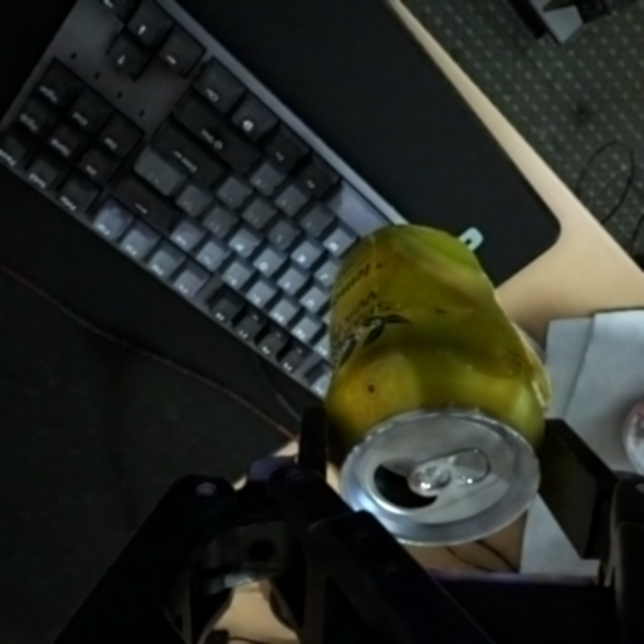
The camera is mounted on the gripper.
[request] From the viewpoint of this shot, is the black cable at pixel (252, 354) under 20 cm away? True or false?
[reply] false
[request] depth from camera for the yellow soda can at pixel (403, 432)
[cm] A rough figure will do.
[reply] approximately 14 cm
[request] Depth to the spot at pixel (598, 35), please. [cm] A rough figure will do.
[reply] approximately 98 cm
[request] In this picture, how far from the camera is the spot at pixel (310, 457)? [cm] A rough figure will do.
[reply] approximately 13 cm
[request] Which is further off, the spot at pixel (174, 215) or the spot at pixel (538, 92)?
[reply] the spot at pixel (538, 92)
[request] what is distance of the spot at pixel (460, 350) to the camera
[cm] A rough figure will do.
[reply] approximately 15 cm
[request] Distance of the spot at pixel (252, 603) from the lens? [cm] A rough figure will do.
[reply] approximately 56 cm
